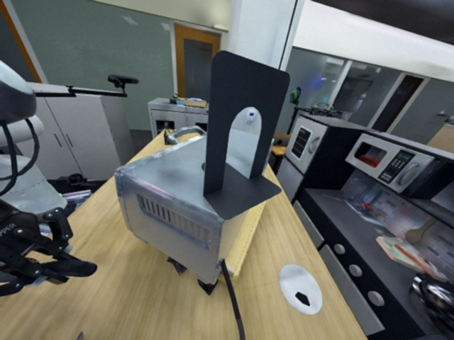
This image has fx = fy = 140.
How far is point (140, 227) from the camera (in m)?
0.282
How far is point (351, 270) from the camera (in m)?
0.533
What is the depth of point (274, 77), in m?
0.166
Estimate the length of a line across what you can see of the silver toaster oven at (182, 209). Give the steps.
True span: about 24.3 cm
Edges: (152, 154), (219, 274)
Apparent span = sqrt((219 - 152)^2 + (274 - 154)^2) = 137 px
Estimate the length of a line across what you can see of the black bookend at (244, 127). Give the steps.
True span: about 17.0 cm
Edges: (238, 214), (250, 59)
Apparent span = sqrt((250 - 238)^2 + (214 - 59)^2) = 155 px
